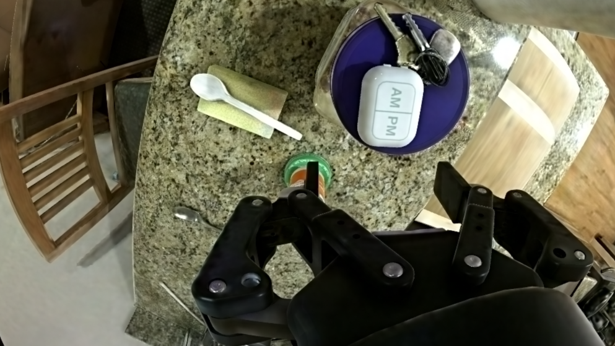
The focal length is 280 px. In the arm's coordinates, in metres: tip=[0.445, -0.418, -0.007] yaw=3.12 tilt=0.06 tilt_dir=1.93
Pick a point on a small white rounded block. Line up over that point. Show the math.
Small white rounded block: pixel (388, 121)
Spot straight below the gripper: (364, 138)
Gap right in the picture ≈ 0.013 m
Gap up in the picture ≈ 0.022 m
Picture right, in the arm's axes = (cos(yaw), sin(yaw)) = (cos(3.12), sin(3.12)) = (-1.000, 0.022)
Picture up, in the arm's axes = (-sin(yaw), cos(yaw)) = (-0.022, -1.000)
Move = gap right · picture right + gap up · picture up = 0.013 · (-1.000, 0.022) + 0.022 · (-0.022, -1.000) = (-0.013, -0.022) m
Goal = tip + move = (0.445, -0.418) + (-0.013, -0.022) = (0.432, -0.440) m
Distance to move = √((-0.013)² + (-0.022)²) = 0.026 m
Lined up before the move (within 0.02 m)? 0.026 ≥ 0.02, so no
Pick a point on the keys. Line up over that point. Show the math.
Keys: pixel (446, 47)
Spot straight below the gripper: (364, 138)
Gap right in the picture ≈ 0.059 m
Gap up in the picture ≈ 0.075 m
Picture right, in the arm's axes = (cos(yaw), sin(yaw)) = (cos(3.12), sin(3.12)) = (-1.000, 0.022)
Picture up, in the arm's axes = (-sin(yaw), cos(yaw)) = (-0.022, -1.000)
Move = gap right · picture right + gap up · picture up = 0.059 · (-1.000, 0.022) + 0.075 · (-0.022, -1.000) = (-0.061, -0.074) m
Goal = tip + move = (0.445, -0.418) + (-0.061, -0.074) = (0.384, -0.492) m
Distance to move = √((-0.061)² + (-0.074)²) = 0.096 m
Lined up before the move (within 0.02 m)? 0.096 ≥ 0.02, so no
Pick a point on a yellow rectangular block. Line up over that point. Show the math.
Yellow rectangular block: pixel (252, 96)
Spot straight below the gripper: (364, 138)
Gap right in the picture ≈ -0.124 m
Gap up in the picture ≈ -0.002 m
Picture right, in the arm's axes = (cos(yaw), sin(yaw)) = (cos(3.12), sin(3.12)) = (-1.000, 0.022)
Picture up, in the arm's axes = (-sin(yaw), cos(yaw)) = (-0.022, -1.000)
Move = gap right · picture right + gap up · picture up = -0.124 · (-1.000, 0.022) + (-0.002) · (-0.022, -1.000) = (0.124, -0.001) m
Goal = tip + move = (0.445, -0.418) + (0.124, -0.001) = (0.569, -0.419) m
Distance to move = √(0.124² + (-0.001)²) = 0.124 m
Lined up before the move (within 0.02 m)? 0.124 ≥ 0.02, so no
